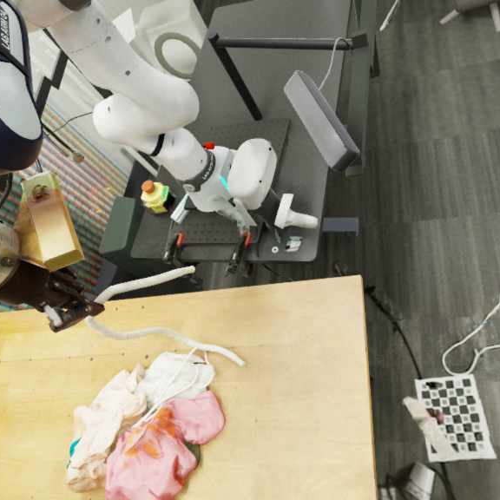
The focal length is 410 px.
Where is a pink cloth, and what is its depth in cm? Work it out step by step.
Pixel: (133, 474)
Edges: (133, 428), (194, 469)
Span in pixels = sqrt((194 - 133)^2 + (469 - 428)^2) = 73 px
Actual span ≈ 14.3 cm
Depth = focal length * actual span / span in pixels = 410 * 14.3 / 73 = 80.3 cm
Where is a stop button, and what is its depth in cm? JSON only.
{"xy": [154, 200], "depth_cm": 125.9}
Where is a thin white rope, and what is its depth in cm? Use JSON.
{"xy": [137, 424], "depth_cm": 81.5}
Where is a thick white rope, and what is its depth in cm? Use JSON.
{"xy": [124, 335], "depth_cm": 73.3}
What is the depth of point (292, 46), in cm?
102.9
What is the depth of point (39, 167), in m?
0.54
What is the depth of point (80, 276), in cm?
194.9
